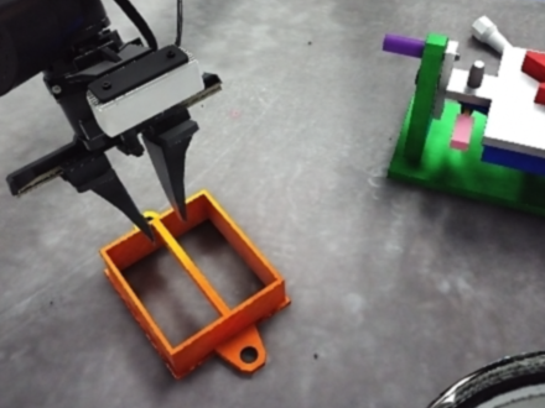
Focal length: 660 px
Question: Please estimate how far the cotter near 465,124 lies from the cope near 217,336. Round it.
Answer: Approximately 0.27 m.

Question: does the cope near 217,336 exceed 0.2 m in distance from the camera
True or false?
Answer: True.

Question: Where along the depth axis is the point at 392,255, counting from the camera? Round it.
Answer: Approximately 0.56 m.

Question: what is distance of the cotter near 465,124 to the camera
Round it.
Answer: Approximately 0.55 m.

